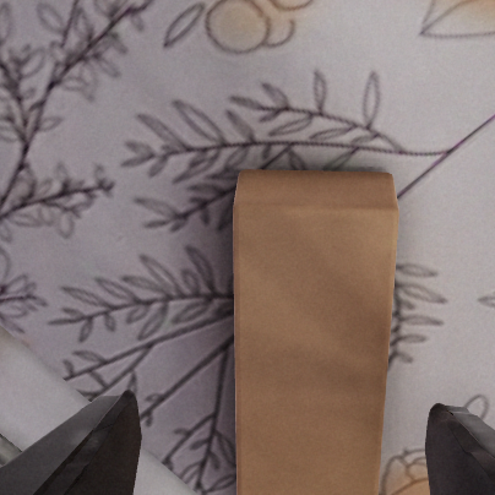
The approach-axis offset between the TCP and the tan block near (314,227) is 1.8 cm.
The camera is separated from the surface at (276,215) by 14.7 cm.
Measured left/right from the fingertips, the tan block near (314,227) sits 0.4 cm right.
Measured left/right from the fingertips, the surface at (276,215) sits 0.2 cm left.
